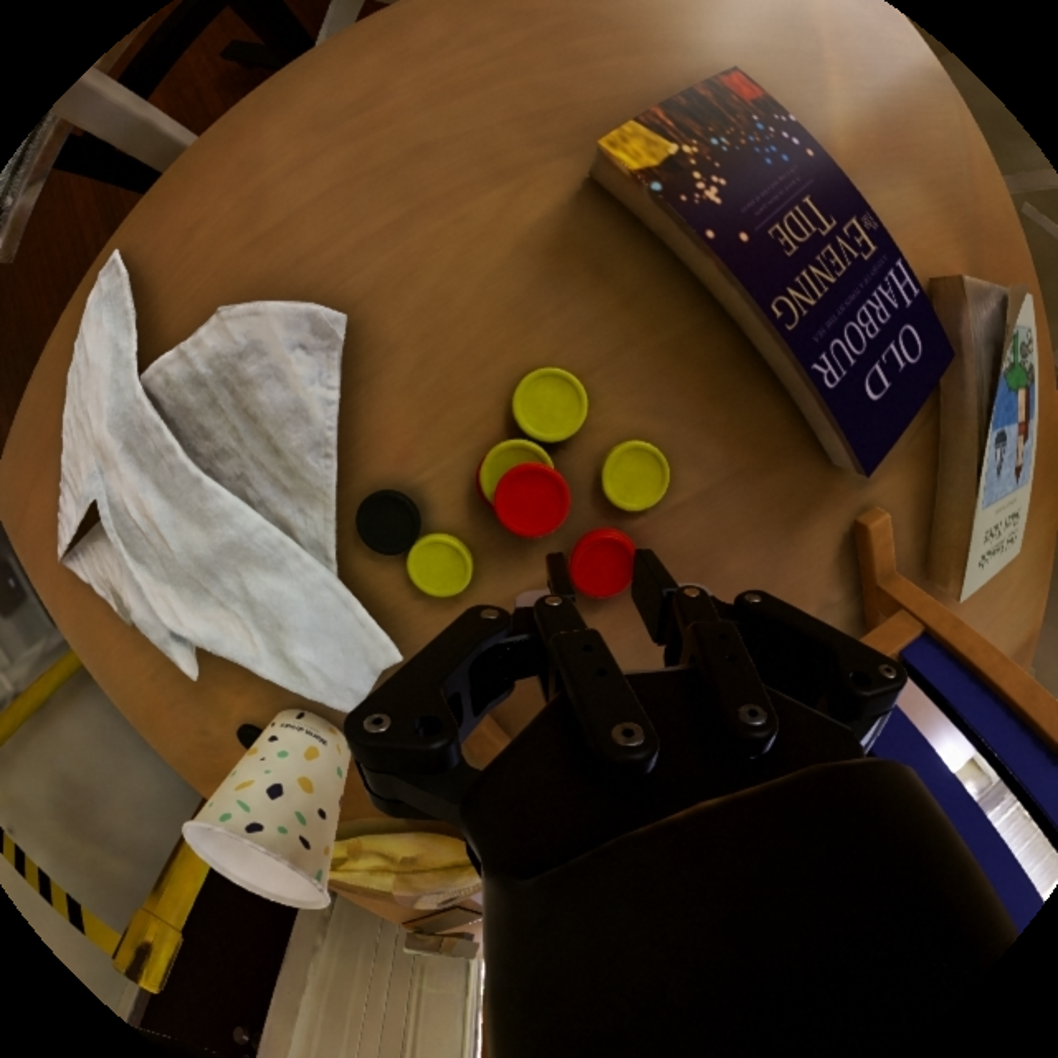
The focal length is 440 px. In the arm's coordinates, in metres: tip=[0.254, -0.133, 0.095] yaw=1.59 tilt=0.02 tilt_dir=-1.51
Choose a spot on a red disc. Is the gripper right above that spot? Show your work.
Red disc: pixel (592, 574)
Going straight down, the gripper lands at: (589, 547)
Offset right in the image ≈ 0.002 m
Offset up in the image ≈ -0.013 m
Image right, in the arm's axes = (cos(yaw), sin(yaw)) = (cos(1.59), sin(1.59)) = (-0.019, 1.000)
Image up, in the arm's axes = (-sin(yaw), cos(yaw)) = (-1.000, -0.019)
Move = offset right * image right + offset up * image up = 0.002 * (-0.019, 1.000) + (-0.013) * (-1.000, -0.019) = (0.013, 0.002) m
Goal = tip + move = (0.254, -0.133) + (0.013, 0.002) = (0.267, -0.131) m
Length of the move = sqrt(0.013^2 + 0.002^2) = 0.013 m
Lined up (within 0.02 m)? 0.013 < 0.02, so yes
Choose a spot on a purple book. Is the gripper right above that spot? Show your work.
Purple book: pixel (820, 285)
Going straight down, the gripper lands at: (589, 547)
Offset right in the image ≈ 0.096 m
Offset up in the image ≈ 0.123 m
Image right, in the arm's axes = (cos(yaw), sin(yaw)) = (cos(1.59), sin(1.59)) = (-0.019, 1.000)
Image up, in the arm's axes = (-sin(yaw), cos(yaw)) = (-1.000, -0.019)
Move = offset right * image right + offset up * image up = 0.096 * (-0.019, 1.000) + 0.123 * (-1.000, -0.019) = (-0.125, 0.094) m
Goal = tip + move = (0.254, -0.133) + (-0.125, 0.094) = (0.129, -0.039) m
Length of the move = sqrt((-0.125)^2 + 0.094^2) = 0.156 m
Lined up (within 0.02 m)? 0.156 >= 0.02, so no
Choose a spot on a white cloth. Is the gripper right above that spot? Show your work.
White cloth: pixel (217, 480)
Going straight down, the gripper lands at: (589, 547)
Offset right in the image ≈ -0.186 m
Offset up in the image ≈ 0.037 m
Image right, in the arm's axes = (cos(yaw), sin(yaw)) = (cos(1.59), sin(1.59)) = (-0.019, 1.000)
Image up, in the arm's axes = (-sin(yaw), cos(yaw)) = (-1.000, -0.019)
Move = offset right * image right + offset up * image up = -0.186 * (-0.019, 1.000) + 0.037 * (-1.000, -0.019) = (-0.033, -0.187) m
Goal = tip + move = (0.254, -0.133) + (-0.033, -0.187) = (0.221, -0.320) m
Length of the move = sqrt((-0.033)^2 + (-0.187)^2) = 0.190 m
Lined up (within 0.02 m)? 0.190 >= 0.02, so no
